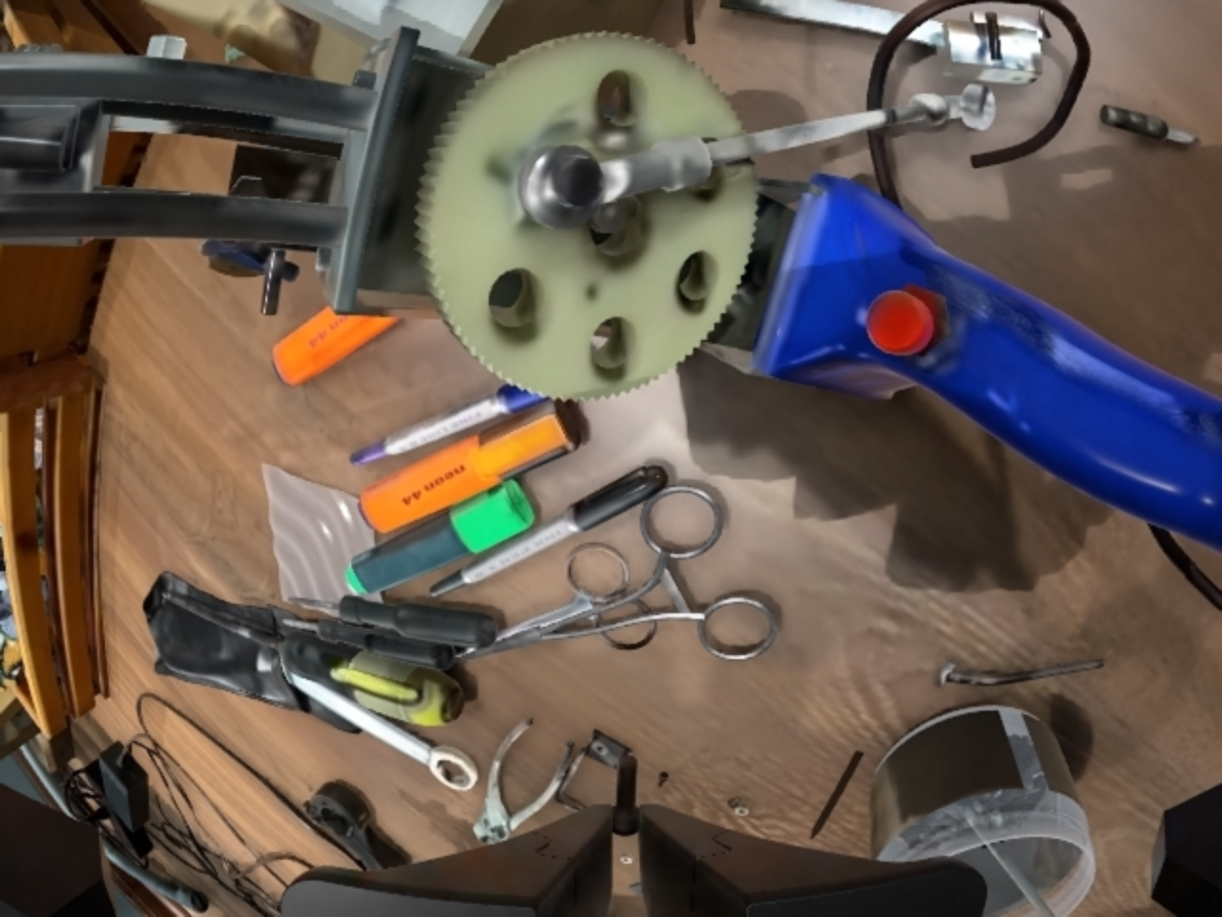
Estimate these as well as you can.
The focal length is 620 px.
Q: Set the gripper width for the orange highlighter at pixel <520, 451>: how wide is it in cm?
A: approx. 2.3 cm
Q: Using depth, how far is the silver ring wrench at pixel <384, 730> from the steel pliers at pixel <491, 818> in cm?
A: approx. 8.5 cm
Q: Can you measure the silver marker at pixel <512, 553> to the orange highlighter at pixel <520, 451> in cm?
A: approx. 5.0 cm
